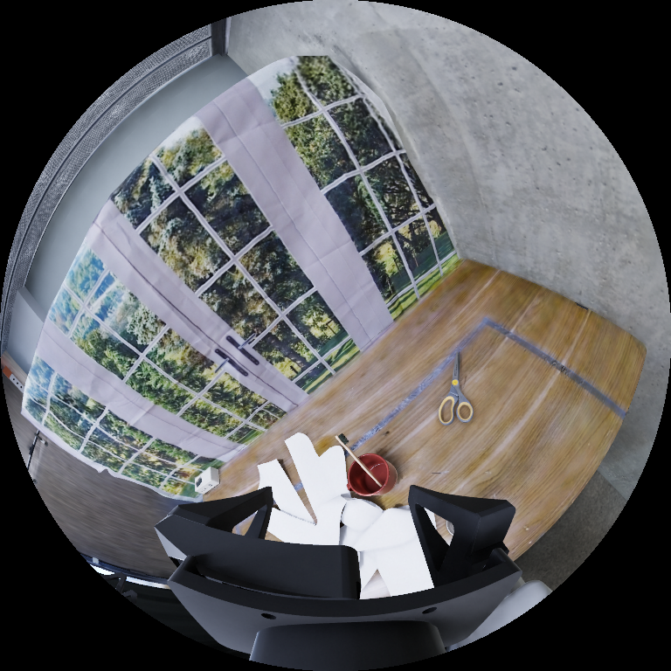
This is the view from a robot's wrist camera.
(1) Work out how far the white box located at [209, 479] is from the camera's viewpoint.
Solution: The white box located at [209, 479] sits about 70.1 cm away.
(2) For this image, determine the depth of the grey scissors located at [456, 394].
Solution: Looks like 49.2 cm.
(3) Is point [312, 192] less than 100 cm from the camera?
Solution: Yep
